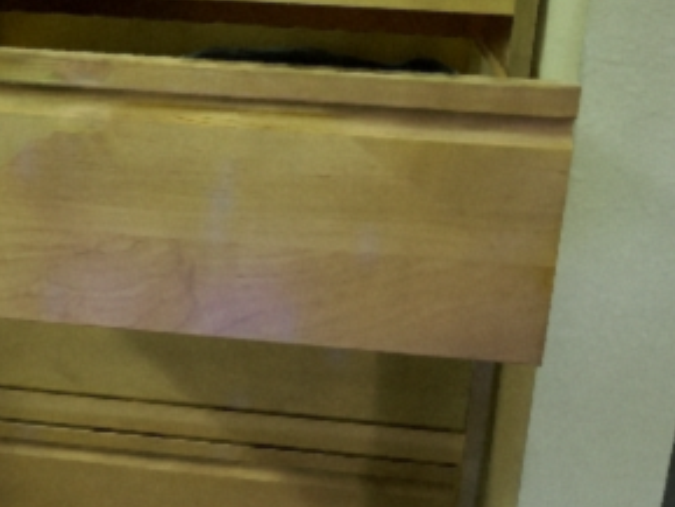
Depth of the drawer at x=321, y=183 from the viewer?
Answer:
69.8 cm
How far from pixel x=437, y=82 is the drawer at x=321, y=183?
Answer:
10.4 cm
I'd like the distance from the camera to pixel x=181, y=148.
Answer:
69.3 cm
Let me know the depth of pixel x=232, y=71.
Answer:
67.3 cm
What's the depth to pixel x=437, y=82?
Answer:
67.2 cm
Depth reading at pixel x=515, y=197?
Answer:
69.7 cm
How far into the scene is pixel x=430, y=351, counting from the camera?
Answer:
73.9 cm
